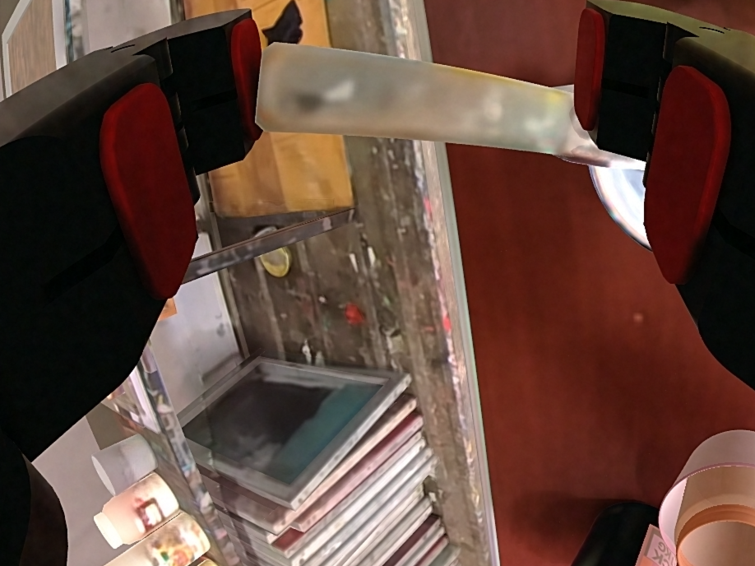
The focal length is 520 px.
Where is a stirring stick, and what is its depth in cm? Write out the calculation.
Position in the image: (469, 107)
Opposite edges: (449, 143), (457, 67)
Apparent span = sqrt((457 - 449)^2 + (143 - 67)^2) = 76 px
Actual span ≈ 2.6 cm
Depth = focal length * actual span / apparent span = 520 * 2.6 / 76 = 17.8 cm
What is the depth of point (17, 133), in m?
0.05
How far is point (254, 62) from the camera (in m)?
0.13
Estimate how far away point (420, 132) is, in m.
0.16
